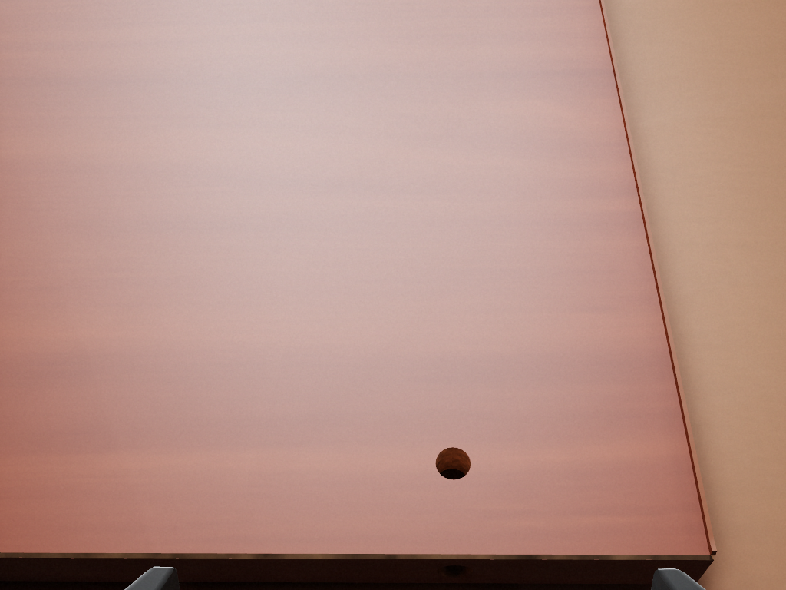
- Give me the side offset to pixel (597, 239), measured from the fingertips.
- right by 5.1 centimeters
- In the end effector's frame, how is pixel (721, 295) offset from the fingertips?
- right by 8.8 centimeters, down by 2.5 centimeters, forward by 14.2 centimeters
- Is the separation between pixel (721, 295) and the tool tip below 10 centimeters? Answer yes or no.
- no
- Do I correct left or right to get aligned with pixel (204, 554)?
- left
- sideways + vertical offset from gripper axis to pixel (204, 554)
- left by 4.4 centimeters, down by 5.1 centimeters
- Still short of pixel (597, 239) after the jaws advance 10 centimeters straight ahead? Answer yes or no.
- yes
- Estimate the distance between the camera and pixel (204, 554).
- 18.9 centimeters
